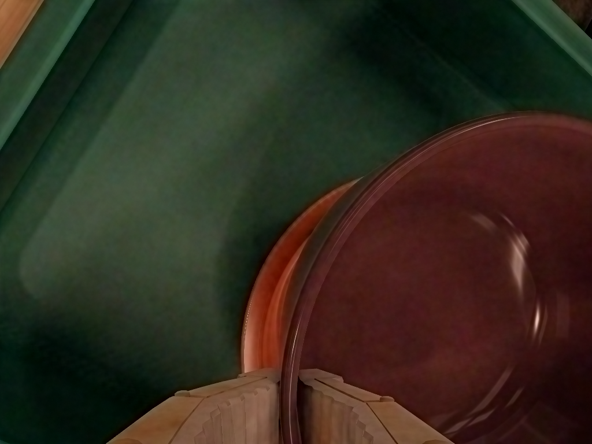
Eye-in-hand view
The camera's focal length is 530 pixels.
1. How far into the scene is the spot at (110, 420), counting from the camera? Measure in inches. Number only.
9.4
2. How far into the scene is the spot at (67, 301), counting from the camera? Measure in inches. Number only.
9.9
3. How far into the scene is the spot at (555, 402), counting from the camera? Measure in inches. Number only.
8.1
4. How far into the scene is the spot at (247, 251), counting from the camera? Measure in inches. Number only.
10.8
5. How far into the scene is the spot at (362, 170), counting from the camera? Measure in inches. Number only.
11.3
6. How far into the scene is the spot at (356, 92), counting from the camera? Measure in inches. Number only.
11.0
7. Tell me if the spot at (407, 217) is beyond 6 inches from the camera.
Yep.
